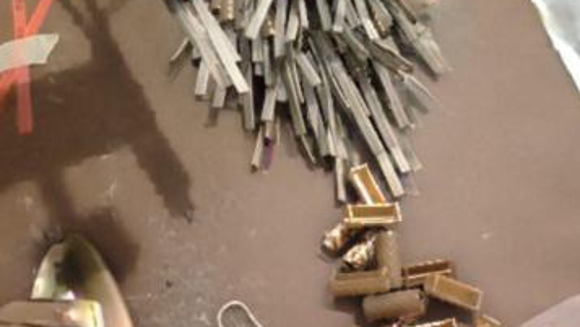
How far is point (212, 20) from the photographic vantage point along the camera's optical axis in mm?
431

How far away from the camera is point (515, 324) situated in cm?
46.2

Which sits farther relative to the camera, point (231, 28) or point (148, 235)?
point (231, 28)

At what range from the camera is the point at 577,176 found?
521mm

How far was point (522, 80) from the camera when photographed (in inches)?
22.02

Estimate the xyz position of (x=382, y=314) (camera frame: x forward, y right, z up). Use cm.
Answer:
(43.8, 5.5, -9.0)

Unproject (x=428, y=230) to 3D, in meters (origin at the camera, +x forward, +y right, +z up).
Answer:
(0.488, 0.093, -0.044)

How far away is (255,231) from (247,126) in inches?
3.04

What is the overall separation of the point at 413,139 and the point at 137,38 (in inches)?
8.61

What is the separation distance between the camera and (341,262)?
18.25 inches

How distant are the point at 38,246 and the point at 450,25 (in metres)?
0.35

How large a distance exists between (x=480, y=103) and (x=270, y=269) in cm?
20.9

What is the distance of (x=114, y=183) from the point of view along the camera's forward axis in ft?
1.57

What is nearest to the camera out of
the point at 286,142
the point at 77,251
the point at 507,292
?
the point at 77,251

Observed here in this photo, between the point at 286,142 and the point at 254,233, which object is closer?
the point at 254,233

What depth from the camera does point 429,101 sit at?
541 millimetres

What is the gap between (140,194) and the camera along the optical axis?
0.48 metres
